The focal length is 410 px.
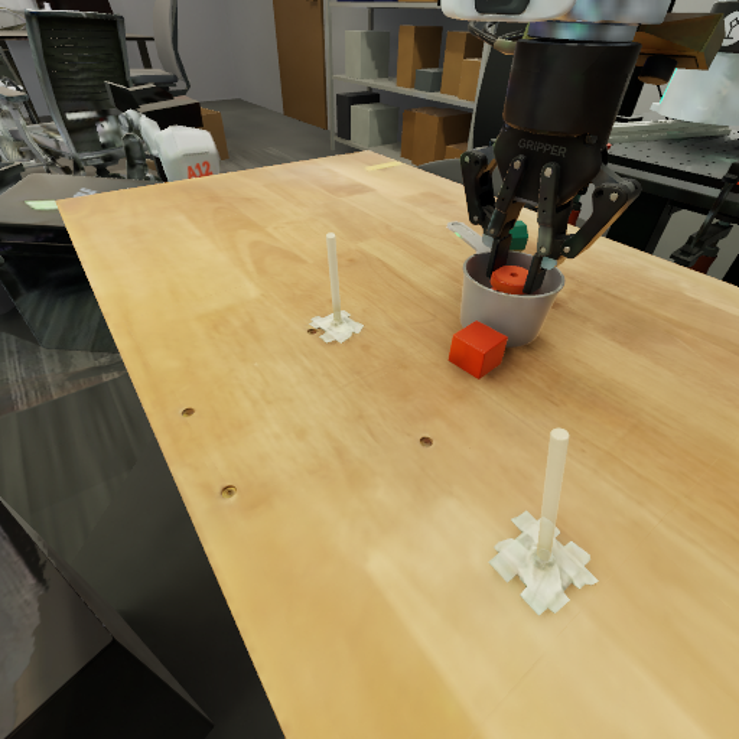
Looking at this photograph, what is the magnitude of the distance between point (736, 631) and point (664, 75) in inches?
13.69

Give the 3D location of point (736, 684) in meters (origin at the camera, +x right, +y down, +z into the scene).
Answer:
(0.167, 0.144, 0.187)

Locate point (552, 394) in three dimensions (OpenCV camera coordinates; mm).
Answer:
(146, 20, 329)

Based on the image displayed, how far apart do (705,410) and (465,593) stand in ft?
0.822

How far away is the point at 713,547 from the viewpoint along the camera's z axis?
0.775ft

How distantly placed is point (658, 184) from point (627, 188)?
42.8 centimetres

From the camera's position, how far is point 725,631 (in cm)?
20.4

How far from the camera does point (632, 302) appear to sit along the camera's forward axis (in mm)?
440

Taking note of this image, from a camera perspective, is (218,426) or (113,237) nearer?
(218,426)

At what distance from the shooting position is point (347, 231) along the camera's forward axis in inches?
22.25

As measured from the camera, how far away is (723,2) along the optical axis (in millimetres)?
578

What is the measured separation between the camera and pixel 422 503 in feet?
0.831

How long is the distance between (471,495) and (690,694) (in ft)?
0.418

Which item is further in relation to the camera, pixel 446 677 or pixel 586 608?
pixel 586 608

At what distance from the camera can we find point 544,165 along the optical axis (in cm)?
29.4

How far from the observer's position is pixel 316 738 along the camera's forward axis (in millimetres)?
170

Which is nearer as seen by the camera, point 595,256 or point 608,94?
point 608,94
